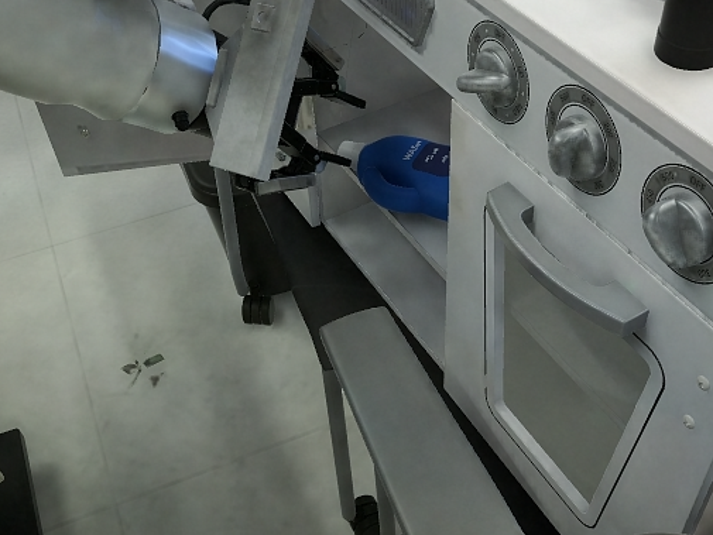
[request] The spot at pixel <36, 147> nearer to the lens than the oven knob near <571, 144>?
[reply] no
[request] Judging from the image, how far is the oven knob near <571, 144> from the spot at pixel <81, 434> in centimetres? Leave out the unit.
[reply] 112
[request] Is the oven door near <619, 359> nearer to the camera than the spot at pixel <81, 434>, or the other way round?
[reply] oven door near <619, 359>
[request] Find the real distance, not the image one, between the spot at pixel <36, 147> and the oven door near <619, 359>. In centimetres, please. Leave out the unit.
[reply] 166
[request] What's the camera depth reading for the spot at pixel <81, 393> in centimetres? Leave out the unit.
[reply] 142
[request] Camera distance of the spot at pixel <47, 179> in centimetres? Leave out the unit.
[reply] 182
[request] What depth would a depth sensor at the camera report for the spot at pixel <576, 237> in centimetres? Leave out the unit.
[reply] 49
